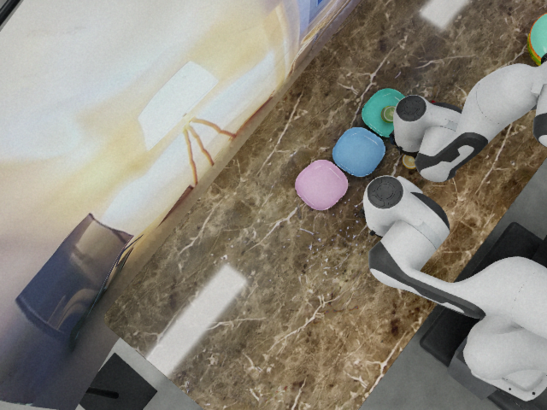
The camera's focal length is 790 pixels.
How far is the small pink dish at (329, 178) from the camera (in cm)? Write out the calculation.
Real size ≈ 13.0 cm
Edge pixels: (305, 201), (338, 168)
Size in the image = √((338 − 305)² + (201 − 168)²) = 47 px
Depth = focal length × real size ÷ size in the image = 790 × 13.0 ÷ 47 = 218.5 cm
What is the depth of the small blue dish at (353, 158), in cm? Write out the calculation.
Real size ≈ 13.2 cm
Edge pixels: (339, 138), (378, 164)
Size in the image = √((378 − 339)² + (164 − 138)²) = 47 px
Depth = focal length × real size ÷ size in the image = 790 × 13.2 ÷ 47 = 221.9 cm
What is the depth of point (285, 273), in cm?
214.7
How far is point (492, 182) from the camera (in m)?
2.13
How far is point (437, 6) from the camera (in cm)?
231.0
